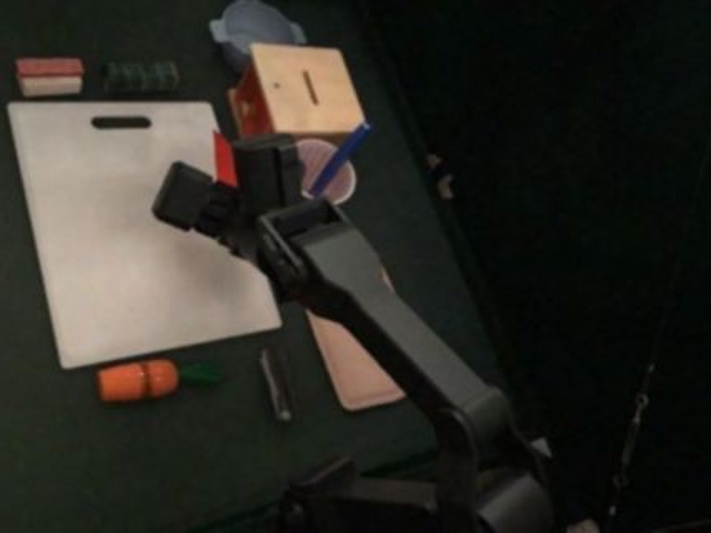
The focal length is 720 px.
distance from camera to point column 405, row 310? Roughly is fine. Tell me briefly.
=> Estimated at 23 inches.
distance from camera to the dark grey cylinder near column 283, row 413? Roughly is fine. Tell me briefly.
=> Estimated at 35 inches.
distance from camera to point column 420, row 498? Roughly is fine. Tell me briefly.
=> Estimated at 24 inches.
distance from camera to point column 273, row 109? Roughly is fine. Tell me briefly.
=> Estimated at 38 inches.
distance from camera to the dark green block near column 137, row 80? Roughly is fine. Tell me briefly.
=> Estimated at 39 inches.
